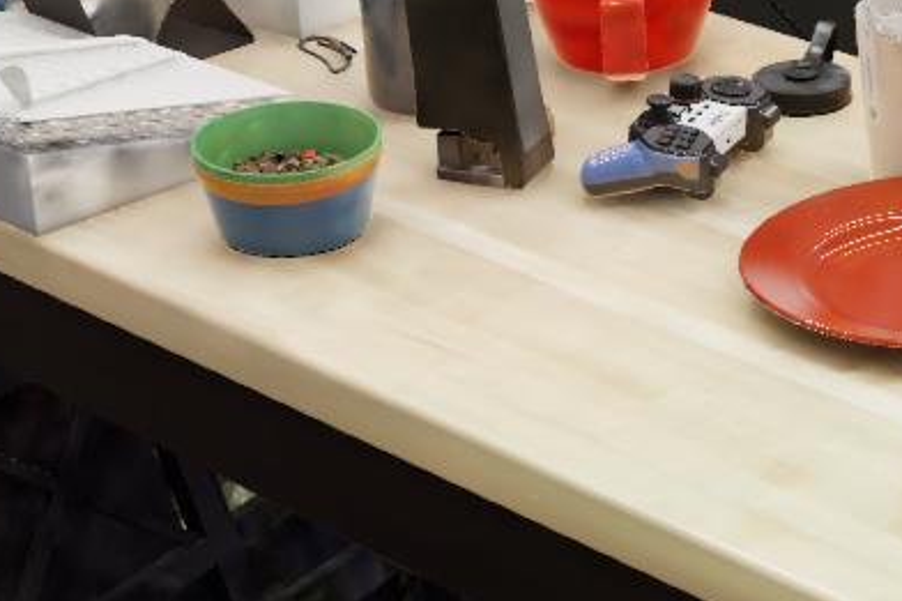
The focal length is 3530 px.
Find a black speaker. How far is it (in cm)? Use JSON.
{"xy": [472, 31], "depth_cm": 226.5}
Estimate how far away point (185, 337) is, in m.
2.169
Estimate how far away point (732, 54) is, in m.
2.523
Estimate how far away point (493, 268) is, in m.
2.194
